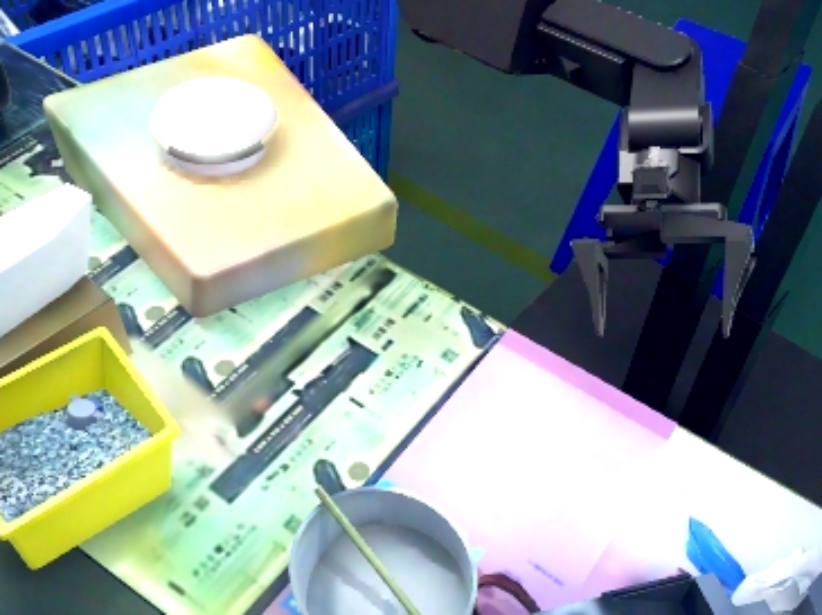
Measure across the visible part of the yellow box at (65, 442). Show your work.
Physical size ≈ 14.0 cm
Edge pixels: (23, 367), (112, 524)
Size in the image = √((112 - 23)² + (524 - 367)²) = 180 px
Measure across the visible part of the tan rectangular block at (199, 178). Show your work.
Physical size ≈ 24.3 cm
Edge pixels: (103, 215), (337, 126)
Size in the image = √((337 - 103)² + (215 - 126)²) = 250 px
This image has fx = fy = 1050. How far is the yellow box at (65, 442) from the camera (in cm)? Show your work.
Distance from the camera = focal length × physical size / size in the image = 1050 × 14.0 / 180 = 81.7 cm
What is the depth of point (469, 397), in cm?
94.5
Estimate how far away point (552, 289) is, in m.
1.789
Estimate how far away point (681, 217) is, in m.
0.844
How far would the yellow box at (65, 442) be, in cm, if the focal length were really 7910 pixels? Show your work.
Distance from the camera = focal length × physical size / size in the image = 7910 × 14.0 / 180 = 615.2 cm
